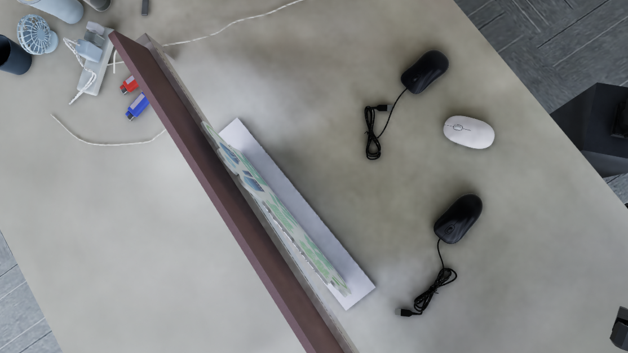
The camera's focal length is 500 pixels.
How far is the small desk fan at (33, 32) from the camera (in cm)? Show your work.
Physical size ≈ 10.6 cm
Opposite edges: (21, 18), (49, 52)
Apparent size = sqrt((49 - 21)^2 + (52 - 18)^2) = 44 px
Depth = focal length * physical size / apparent size = 500 * 10.6 / 44 = 120.5 cm
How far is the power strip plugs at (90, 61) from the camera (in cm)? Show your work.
Physical size ≈ 17.3 cm
Opposite edges: (87, 22), (94, 95)
Apparent size = sqrt((94 - 87)^2 + (95 - 22)^2) = 73 px
Depth = focal length * physical size / apparent size = 500 * 17.3 / 73 = 118.5 cm
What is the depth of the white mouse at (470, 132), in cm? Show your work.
Physical size ≈ 10.0 cm
Opposite edges: (444, 124), (493, 140)
Apparent size = sqrt((493 - 444)^2 + (140 - 124)^2) = 52 px
Depth = focal length * physical size / apparent size = 500 * 10.0 / 52 = 96.2 cm
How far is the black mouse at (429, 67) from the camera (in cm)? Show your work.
Physical size ≈ 10.2 cm
Opposite edges: (407, 88), (444, 54)
Apparent size = sqrt((444 - 407)^2 + (88 - 54)^2) = 50 px
Depth = focal length * physical size / apparent size = 500 * 10.2 / 50 = 102.0 cm
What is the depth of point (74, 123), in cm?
125.5
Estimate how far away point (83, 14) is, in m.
1.28
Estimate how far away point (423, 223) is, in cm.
104.3
